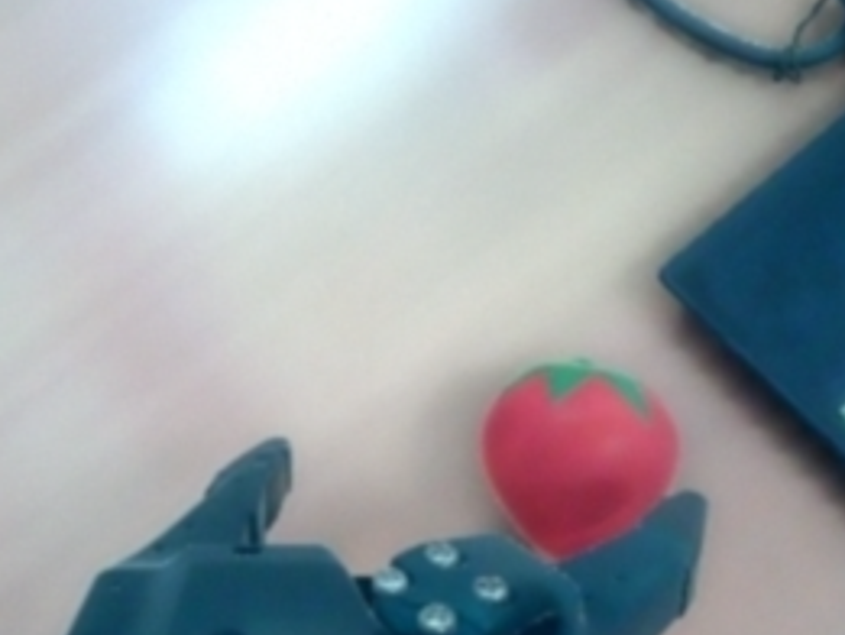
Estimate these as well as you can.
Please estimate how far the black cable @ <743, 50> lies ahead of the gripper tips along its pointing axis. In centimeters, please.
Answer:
about 10.3 cm
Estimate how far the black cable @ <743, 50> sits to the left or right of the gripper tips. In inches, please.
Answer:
right by 5.2 in
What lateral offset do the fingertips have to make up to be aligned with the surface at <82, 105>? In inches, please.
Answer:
left by 4.2 in
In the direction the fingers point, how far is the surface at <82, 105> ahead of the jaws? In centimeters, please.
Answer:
about 14.4 cm
